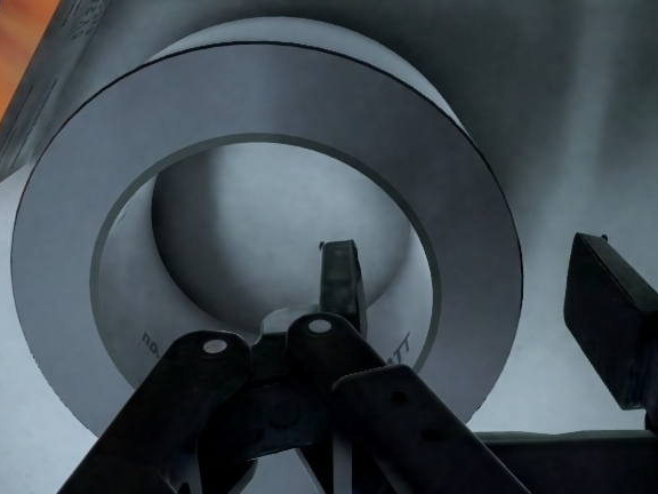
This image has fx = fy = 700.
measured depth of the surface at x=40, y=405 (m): 0.233
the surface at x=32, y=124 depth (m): 0.180
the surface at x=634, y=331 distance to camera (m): 0.137
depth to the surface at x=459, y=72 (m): 0.189
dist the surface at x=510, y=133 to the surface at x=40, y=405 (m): 0.174
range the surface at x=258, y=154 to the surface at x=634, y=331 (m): 0.109
